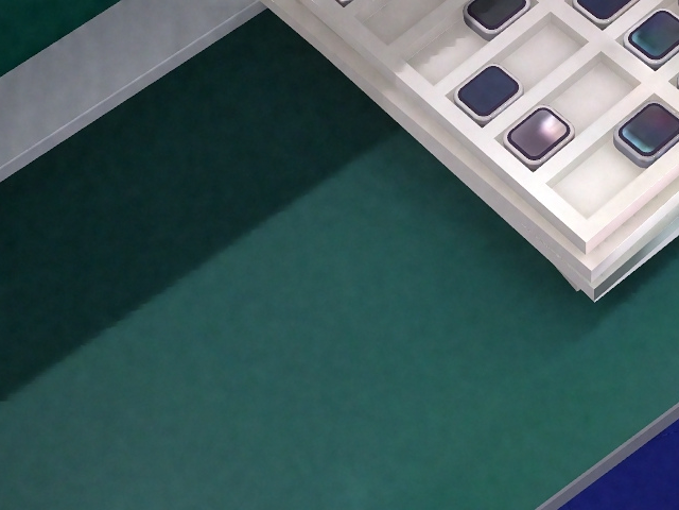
Query: I need to know which of the stacked tray at (641, 249) and the spot at (332, 146) is farther from the camera.
Result: The spot at (332, 146)
Query: Can you tell if the spot at (614, 48) is more than 0.42 m away from the camera? Write 1 for yes and 0 for no.
Result: 1
Query: How far is the spot at (486, 159) from where the picture was taken (meters)? Roughly is fine.
Result: 1.00 m
Query: Depth of the spot at (468, 271) from the viewer (meters)? Roughly is fine.
Result: 1.06 m
Query: How far away does the spot at (138, 395) sit from the point where this was shot (meters)? Roughly is fine.
Result: 1.06 m
